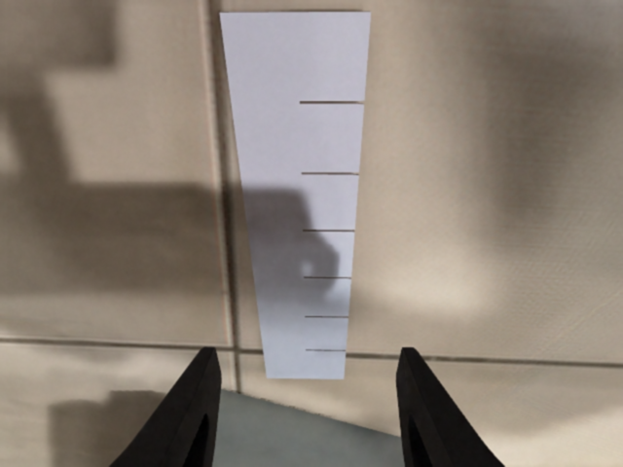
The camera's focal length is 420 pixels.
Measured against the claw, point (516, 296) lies right.
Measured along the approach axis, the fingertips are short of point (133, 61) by 41 millimeters.
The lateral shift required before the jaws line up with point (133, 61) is 42 millimeters left.
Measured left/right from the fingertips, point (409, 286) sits 36 millimeters right.
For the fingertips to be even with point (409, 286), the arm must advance 42 millimeters.
